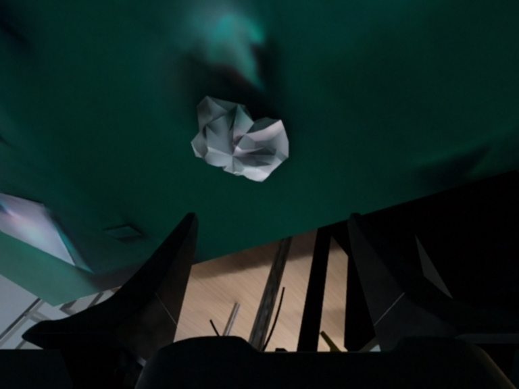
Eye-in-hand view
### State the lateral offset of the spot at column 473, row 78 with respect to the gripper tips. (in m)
0.132 m to the right to line up with the spot at column 473, row 78.

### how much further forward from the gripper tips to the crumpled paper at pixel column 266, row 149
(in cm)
7.9 cm.

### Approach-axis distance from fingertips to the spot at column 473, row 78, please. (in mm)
The spot at column 473, row 78: 77 mm.

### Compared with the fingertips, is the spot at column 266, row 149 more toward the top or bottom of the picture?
The spot at column 266, row 149 is nearer the top of the picture than the fingertips.

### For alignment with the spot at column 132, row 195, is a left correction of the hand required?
Yes

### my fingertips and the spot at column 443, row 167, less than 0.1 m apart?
No

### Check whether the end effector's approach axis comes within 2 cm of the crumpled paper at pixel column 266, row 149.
Yes

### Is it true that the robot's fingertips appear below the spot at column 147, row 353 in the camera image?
No.

